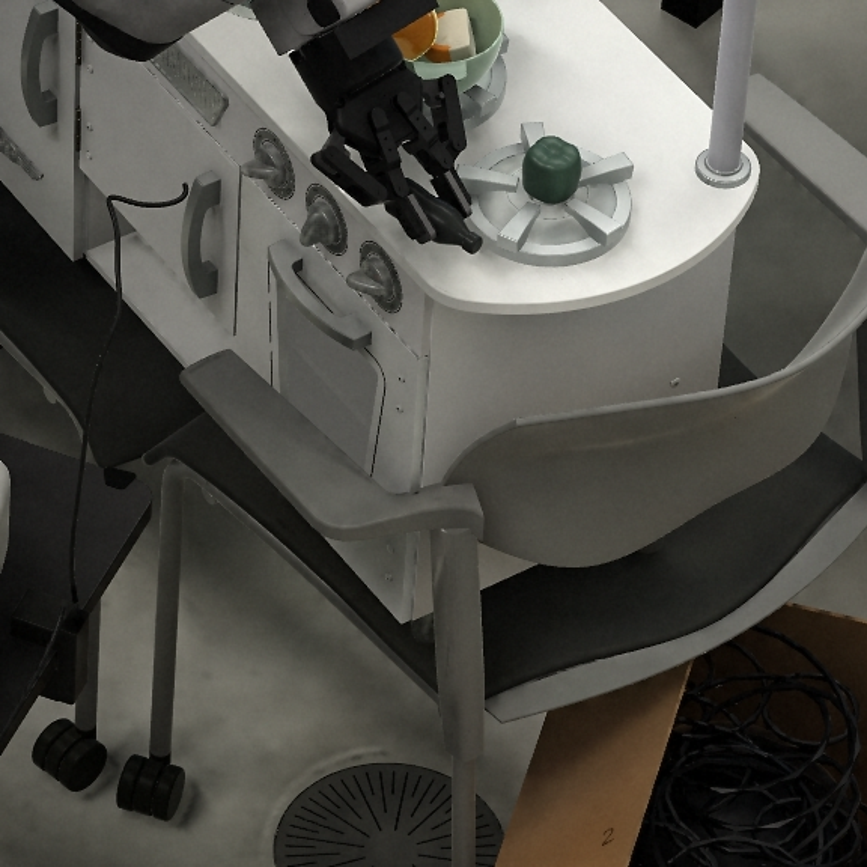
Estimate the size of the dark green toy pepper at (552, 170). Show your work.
Actual span ~ 5.2 cm
Opposite edges: (552, 135), (552, 203)
Span in pixels = 203 - 135 = 68 px
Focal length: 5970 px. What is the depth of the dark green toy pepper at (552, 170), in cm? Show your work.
Distance = focal length * actual span / span in pixels = 5970 * 5.2 / 68 = 456.5 cm
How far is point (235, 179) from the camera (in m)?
4.71
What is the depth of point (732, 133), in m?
4.57
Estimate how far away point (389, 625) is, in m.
4.86
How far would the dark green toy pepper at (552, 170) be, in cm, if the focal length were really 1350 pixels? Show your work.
Distance = focal length * actual span / span in pixels = 1350 * 5.2 / 68 = 103.2 cm
